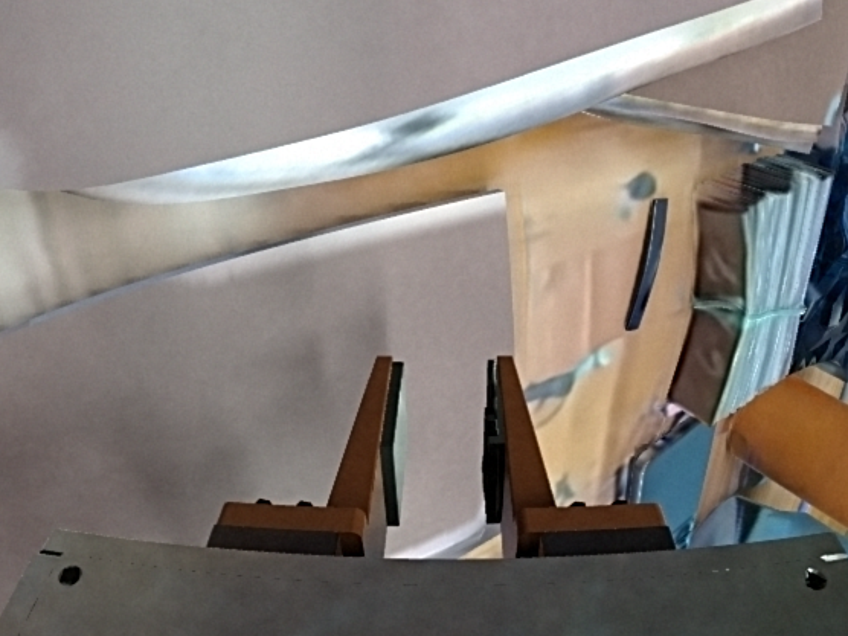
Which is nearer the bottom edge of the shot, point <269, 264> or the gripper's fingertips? the gripper's fingertips
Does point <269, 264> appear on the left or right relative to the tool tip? left
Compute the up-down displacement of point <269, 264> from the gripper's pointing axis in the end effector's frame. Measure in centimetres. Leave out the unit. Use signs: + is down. -3
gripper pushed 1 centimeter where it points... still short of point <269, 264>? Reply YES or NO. YES
